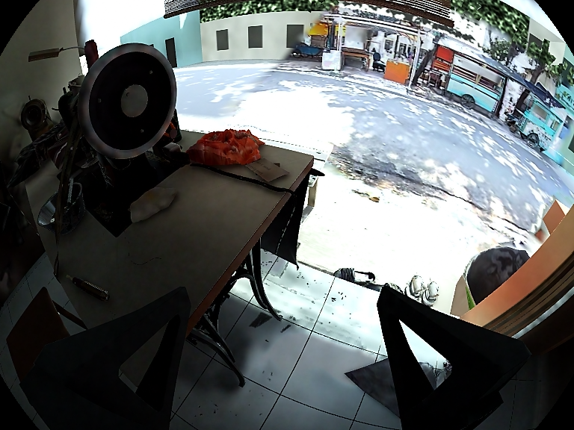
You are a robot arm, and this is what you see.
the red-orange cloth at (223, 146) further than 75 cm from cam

nope

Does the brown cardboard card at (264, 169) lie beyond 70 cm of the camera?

nope

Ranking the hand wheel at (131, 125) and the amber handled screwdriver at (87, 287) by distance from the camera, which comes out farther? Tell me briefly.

The hand wheel is the farther one.

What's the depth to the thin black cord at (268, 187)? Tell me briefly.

Maybe 29.9 cm.

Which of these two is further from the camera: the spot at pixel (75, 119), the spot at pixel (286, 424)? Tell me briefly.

The spot at pixel (286, 424), by depth.

